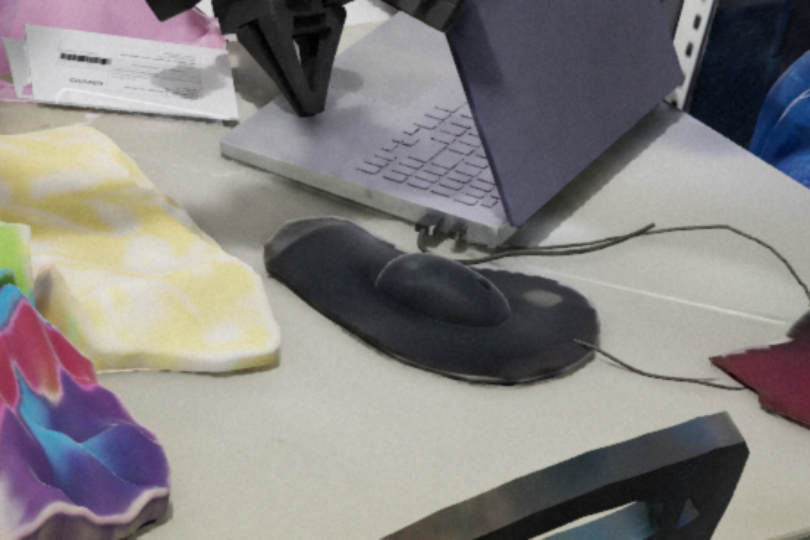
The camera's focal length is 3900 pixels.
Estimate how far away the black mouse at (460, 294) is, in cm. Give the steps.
Real size ≈ 9.0 cm
Opposite edges: (383, 269), (510, 311)
Size in the image = √((510 - 383)² + (311 - 269)²) = 134 px
Distance = focal length · real size / size in the image = 3900 · 9.0 / 134 = 261.9 cm
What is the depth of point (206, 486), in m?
2.355
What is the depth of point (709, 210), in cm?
287.7
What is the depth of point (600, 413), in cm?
254.6
